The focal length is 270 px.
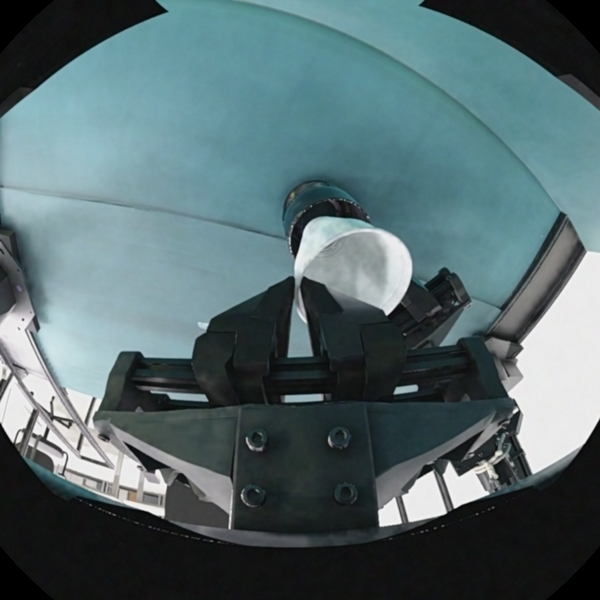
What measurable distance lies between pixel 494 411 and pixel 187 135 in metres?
0.294

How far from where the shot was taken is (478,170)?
0.833ft

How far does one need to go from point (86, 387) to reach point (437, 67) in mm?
772

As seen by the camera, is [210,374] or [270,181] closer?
[210,374]

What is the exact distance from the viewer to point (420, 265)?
0.336m

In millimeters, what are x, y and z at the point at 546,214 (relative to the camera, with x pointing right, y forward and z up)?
(414, 297, 143)

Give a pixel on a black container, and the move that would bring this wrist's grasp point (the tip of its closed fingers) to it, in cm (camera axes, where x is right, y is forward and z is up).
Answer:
(340,197), offset (3.3, 3.3, 6.9)

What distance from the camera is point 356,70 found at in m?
0.184

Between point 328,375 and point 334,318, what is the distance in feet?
0.067

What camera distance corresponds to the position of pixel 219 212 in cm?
26.3

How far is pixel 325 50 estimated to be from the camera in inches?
6.69

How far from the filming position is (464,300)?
0.233 meters

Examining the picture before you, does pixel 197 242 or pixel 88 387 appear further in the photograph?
pixel 88 387

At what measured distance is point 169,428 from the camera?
0.060 m

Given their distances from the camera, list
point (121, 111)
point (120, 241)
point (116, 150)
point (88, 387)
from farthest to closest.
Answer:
1. point (88, 387)
2. point (120, 241)
3. point (116, 150)
4. point (121, 111)

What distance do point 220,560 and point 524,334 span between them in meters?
0.721

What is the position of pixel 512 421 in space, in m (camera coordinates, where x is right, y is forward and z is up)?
(0.397, 0.350, -0.227)

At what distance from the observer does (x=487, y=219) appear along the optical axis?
0.299 metres
